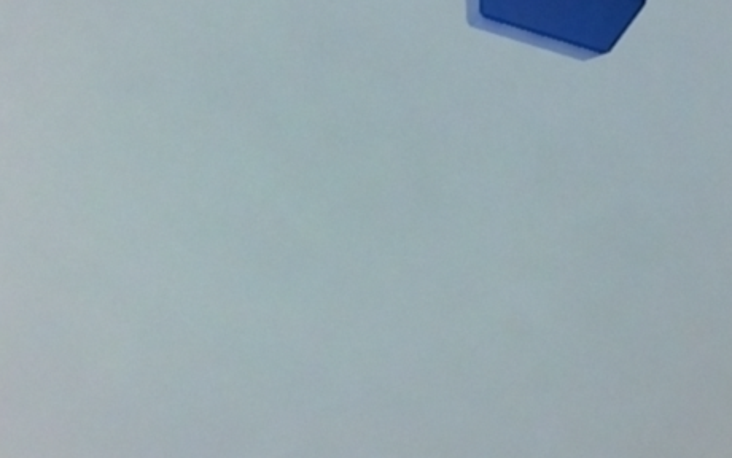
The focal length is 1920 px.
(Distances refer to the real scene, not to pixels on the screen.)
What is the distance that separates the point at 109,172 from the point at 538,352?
110mm

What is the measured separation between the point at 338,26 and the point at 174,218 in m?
0.057

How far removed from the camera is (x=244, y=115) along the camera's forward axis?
43.3cm

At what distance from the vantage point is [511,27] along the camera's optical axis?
0.135 m

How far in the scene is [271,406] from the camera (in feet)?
1.452

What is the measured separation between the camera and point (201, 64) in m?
0.430

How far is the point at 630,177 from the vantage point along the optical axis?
456mm

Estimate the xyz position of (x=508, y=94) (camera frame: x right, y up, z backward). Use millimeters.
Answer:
(33, 31, -447)

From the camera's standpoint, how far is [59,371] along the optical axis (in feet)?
1.413

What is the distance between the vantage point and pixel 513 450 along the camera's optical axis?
0.457 metres

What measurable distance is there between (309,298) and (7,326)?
69 millimetres

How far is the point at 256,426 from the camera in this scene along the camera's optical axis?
0.443 meters

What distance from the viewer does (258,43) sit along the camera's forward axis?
1.418ft

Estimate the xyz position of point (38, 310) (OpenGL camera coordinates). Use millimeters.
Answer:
(-73, -18, -428)

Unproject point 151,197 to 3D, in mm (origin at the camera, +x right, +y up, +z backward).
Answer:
(-48, 7, -431)
